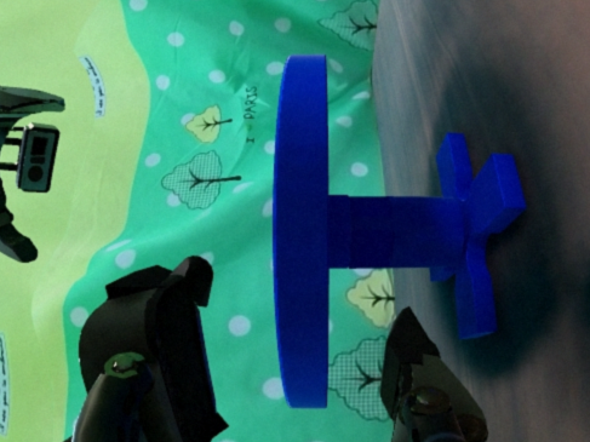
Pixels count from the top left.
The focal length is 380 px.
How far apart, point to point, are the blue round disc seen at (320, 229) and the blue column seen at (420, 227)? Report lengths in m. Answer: 0.097m.
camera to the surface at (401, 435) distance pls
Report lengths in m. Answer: 0.066m.
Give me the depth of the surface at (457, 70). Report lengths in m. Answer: 0.230m.
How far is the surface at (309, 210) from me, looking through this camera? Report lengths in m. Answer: 0.121m.
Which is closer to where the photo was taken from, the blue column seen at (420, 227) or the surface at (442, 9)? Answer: The blue column seen at (420, 227).
